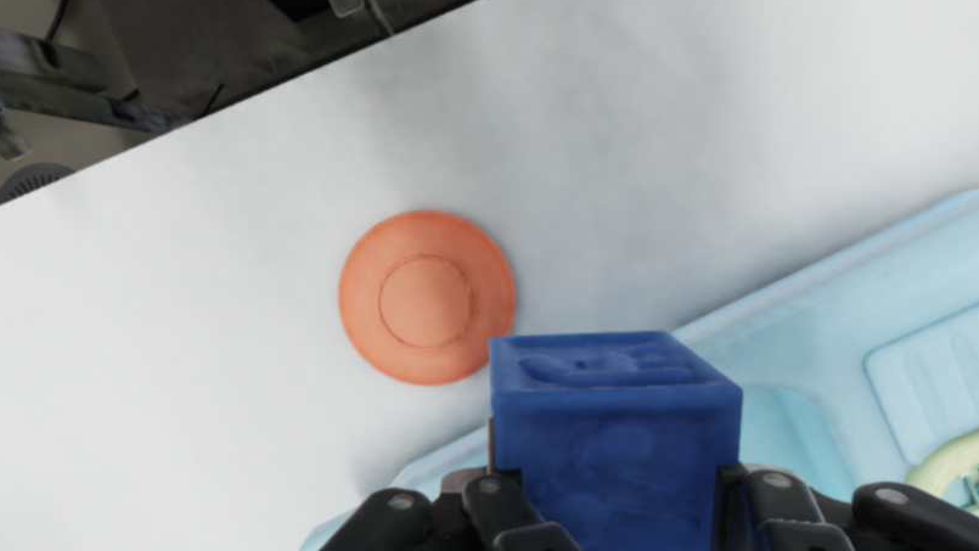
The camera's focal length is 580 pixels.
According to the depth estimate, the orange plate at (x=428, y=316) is 31 cm from the camera.
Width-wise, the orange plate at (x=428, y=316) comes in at 10 cm.
